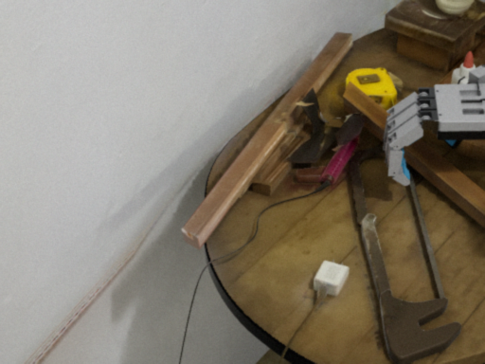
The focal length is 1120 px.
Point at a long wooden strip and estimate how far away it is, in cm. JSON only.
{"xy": [206, 213], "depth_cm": 180.3}
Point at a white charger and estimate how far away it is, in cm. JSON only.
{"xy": [328, 272], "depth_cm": 175.7}
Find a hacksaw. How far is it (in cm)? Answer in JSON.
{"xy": [422, 345], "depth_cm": 164.2}
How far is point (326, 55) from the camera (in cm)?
217.5
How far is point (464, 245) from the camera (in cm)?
184.3
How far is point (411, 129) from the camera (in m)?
1.80
